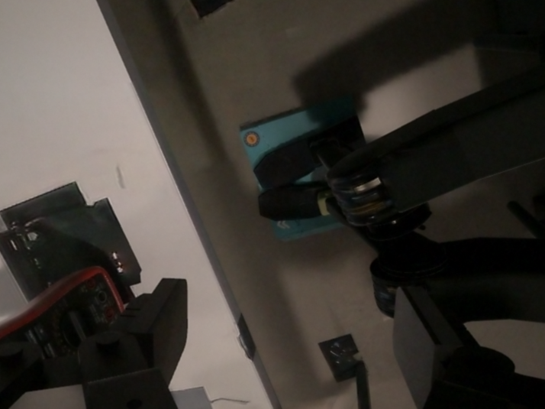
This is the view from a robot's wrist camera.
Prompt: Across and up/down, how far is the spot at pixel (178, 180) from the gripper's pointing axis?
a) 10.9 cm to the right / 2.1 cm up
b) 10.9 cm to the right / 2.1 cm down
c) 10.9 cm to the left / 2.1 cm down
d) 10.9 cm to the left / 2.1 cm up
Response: c

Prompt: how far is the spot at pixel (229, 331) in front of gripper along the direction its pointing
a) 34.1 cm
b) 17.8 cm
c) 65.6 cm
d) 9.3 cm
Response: a

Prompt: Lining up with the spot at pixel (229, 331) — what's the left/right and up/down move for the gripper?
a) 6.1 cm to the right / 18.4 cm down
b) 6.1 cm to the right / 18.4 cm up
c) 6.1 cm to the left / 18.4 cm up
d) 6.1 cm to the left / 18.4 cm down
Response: d

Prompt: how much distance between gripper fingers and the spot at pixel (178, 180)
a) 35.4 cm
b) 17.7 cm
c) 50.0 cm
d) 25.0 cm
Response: a

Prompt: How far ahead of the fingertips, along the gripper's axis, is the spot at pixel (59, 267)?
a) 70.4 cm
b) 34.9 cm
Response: b

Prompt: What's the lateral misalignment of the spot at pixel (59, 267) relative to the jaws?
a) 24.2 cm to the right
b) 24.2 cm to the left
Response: b

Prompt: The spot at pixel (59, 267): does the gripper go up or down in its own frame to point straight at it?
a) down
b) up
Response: a

